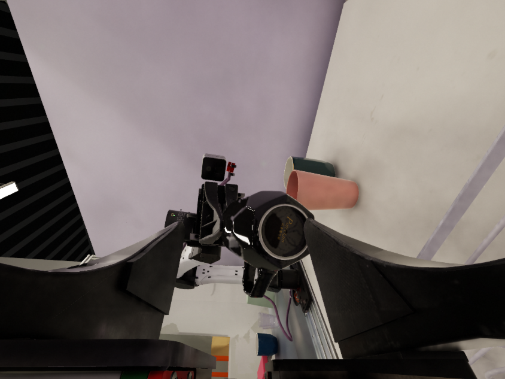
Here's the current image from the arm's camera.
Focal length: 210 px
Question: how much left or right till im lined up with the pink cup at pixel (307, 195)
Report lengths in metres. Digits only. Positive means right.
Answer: 0.137

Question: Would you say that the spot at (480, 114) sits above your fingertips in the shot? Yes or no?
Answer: yes

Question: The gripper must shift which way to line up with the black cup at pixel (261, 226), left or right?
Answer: right

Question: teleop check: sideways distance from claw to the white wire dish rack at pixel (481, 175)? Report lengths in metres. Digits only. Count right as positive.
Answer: 0.141

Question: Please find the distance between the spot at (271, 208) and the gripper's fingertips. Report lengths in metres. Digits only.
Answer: 0.038

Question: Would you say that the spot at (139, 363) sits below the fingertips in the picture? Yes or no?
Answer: yes

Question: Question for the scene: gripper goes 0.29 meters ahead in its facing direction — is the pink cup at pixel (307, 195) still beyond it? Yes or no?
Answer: no

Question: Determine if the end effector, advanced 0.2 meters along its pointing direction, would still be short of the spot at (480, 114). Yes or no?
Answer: no

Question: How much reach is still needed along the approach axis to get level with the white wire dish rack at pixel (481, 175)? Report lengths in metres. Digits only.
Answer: 0.007

